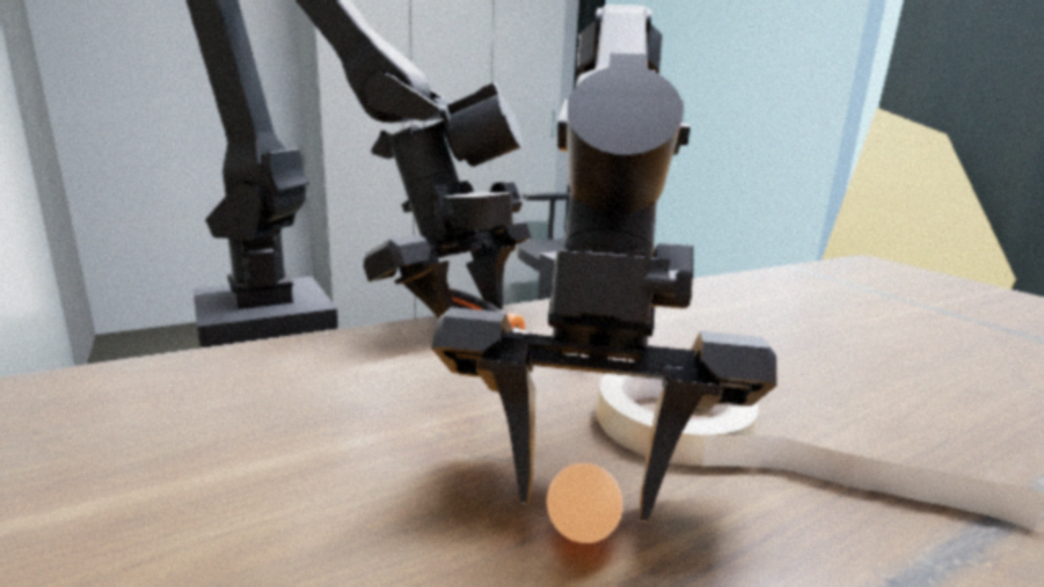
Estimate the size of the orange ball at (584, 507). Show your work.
Real span ≈ 4.0 cm
Edges: (584, 463), (584, 542)
Span in the image = 542 − 463 = 79 px
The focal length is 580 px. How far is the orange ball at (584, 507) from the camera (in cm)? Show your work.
Depth = focal length × real span ÷ span in the image = 580 × 4.0 ÷ 79 = 29.4 cm
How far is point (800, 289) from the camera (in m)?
0.802
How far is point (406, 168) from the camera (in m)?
0.579
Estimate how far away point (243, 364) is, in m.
0.506
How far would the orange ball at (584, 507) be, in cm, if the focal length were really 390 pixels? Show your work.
Depth = focal length × real span ÷ span in the image = 390 × 4.0 ÷ 79 = 19.7 cm
